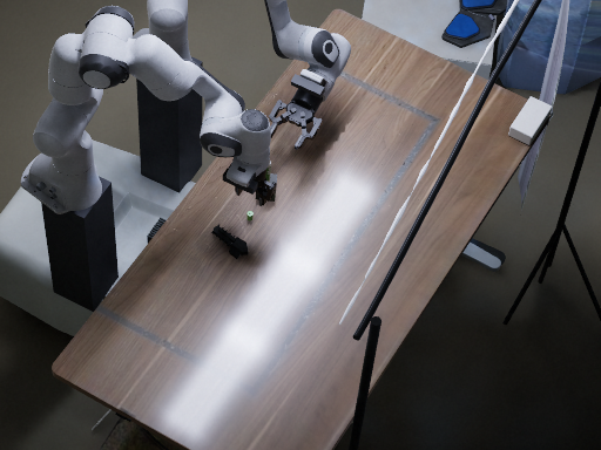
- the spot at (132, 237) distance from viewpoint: 5.03 metres
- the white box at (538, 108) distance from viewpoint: 4.66 metres
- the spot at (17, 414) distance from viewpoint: 5.03 metres
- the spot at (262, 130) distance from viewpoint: 4.08 metres
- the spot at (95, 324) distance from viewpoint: 4.24 metres
